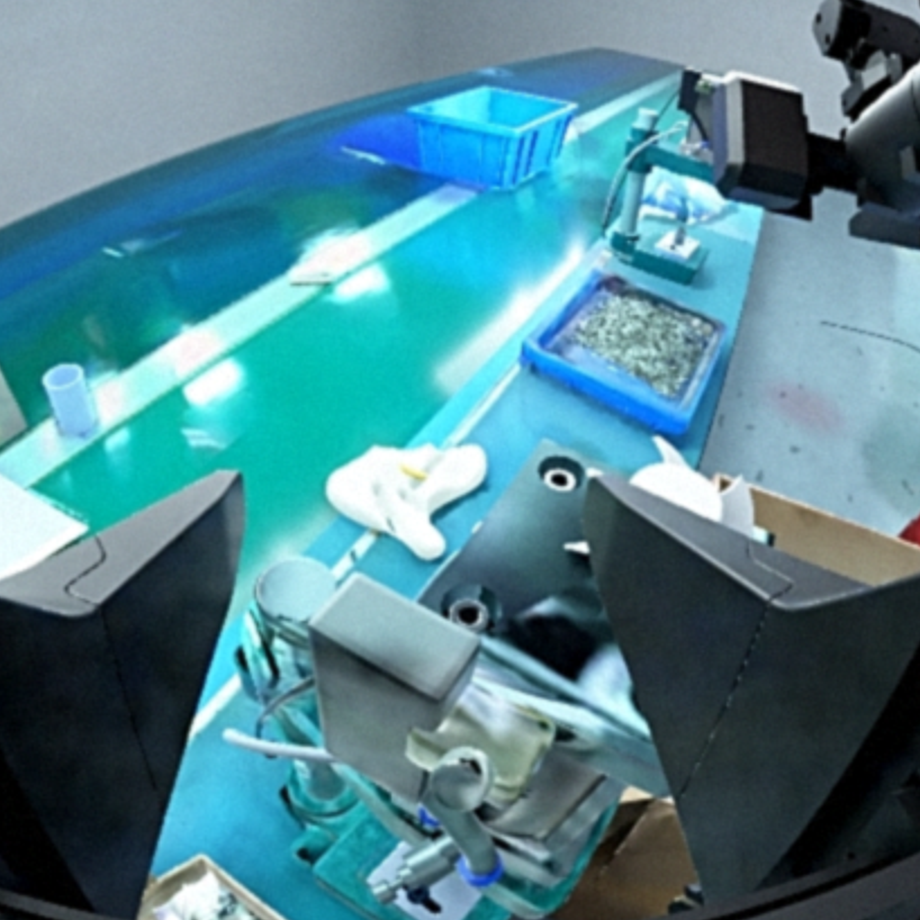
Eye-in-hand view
(1) the point at (367, 896) less than 80 centimetres from the end effector fingertips
Yes or no?
Solution: yes
(2) the point at (804, 167) less than 10 centimetres from the end effector fingertips
Yes or no?
Solution: no
